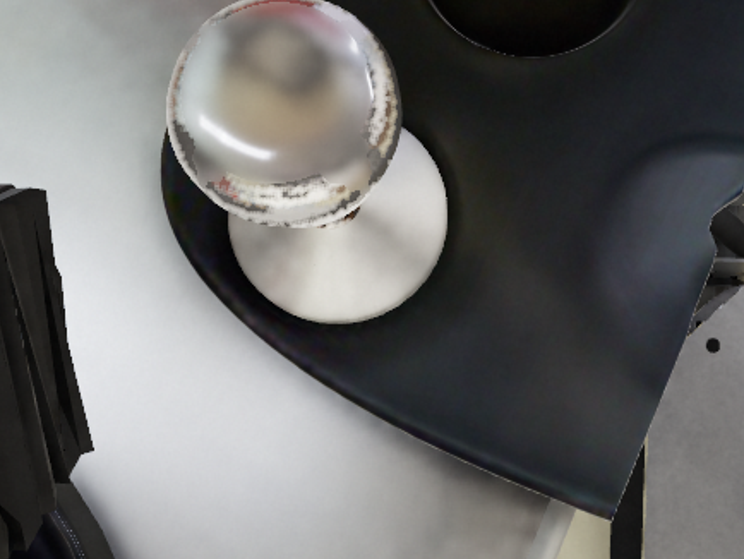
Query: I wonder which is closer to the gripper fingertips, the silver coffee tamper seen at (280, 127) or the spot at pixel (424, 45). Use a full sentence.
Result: For the silver coffee tamper seen at (280, 127) versus the spot at pixel (424, 45), the item nearer the tool tip is the silver coffee tamper seen at (280, 127).
